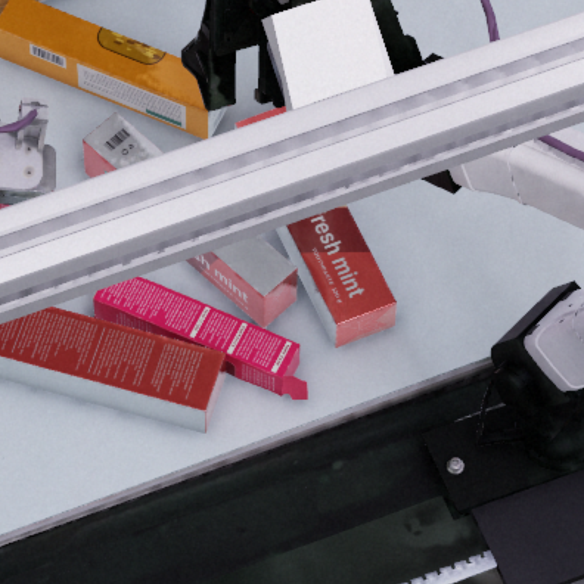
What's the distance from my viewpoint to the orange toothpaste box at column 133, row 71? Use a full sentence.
In this image, the depth of the orange toothpaste box at column 133, row 71 is roughly 9.7 ft.
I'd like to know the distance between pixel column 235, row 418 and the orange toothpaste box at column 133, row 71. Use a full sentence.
Going straight from pixel column 235, row 418 to the orange toothpaste box at column 133, row 71 covers 1.0 ft.
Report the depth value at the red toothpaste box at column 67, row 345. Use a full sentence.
The depth at the red toothpaste box at column 67, row 345 is 9.3 ft.
